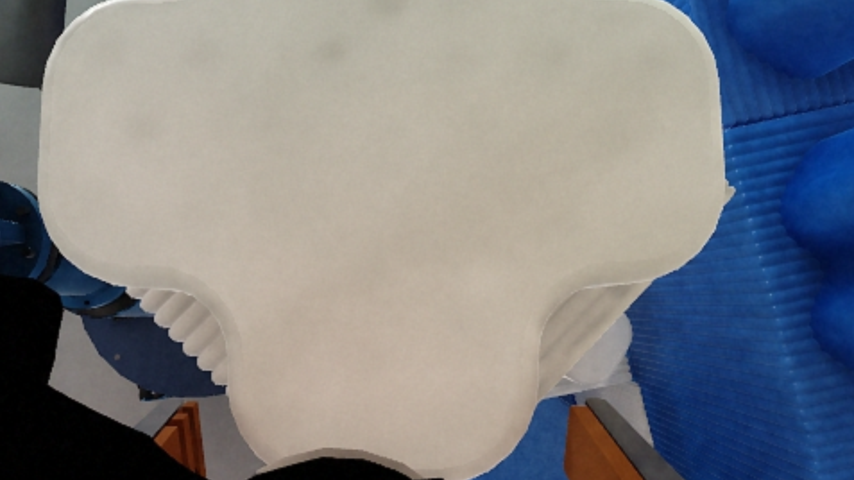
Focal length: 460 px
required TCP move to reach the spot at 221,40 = 0.03 metres to the left / 0.07 metres up / 0.02 metres forward
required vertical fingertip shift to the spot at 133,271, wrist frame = 0.03 metres up
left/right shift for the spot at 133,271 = 0.05 metres to the left
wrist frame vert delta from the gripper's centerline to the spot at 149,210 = 0.04 metres up
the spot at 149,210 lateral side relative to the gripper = Left
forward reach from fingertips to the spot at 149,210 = 0.01 metres
